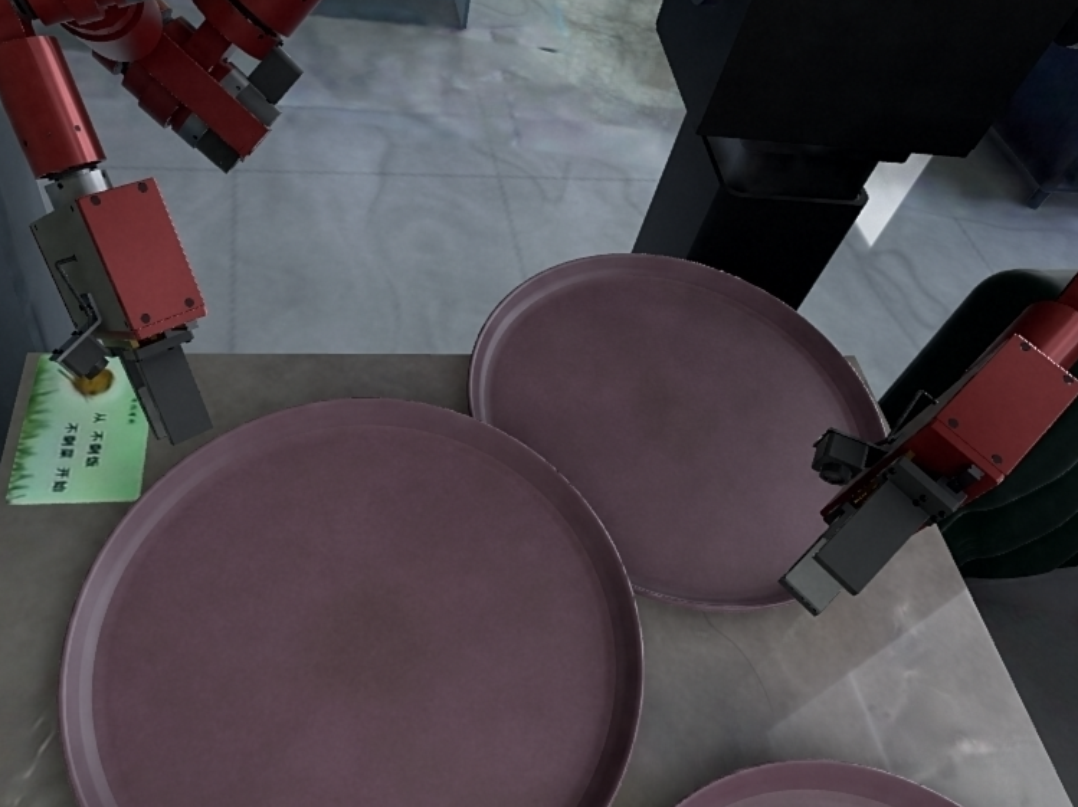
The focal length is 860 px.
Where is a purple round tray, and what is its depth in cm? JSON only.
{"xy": [433, 603], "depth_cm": 56.5}
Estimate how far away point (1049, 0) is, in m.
0.711
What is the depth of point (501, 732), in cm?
52.4
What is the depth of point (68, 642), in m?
0.509
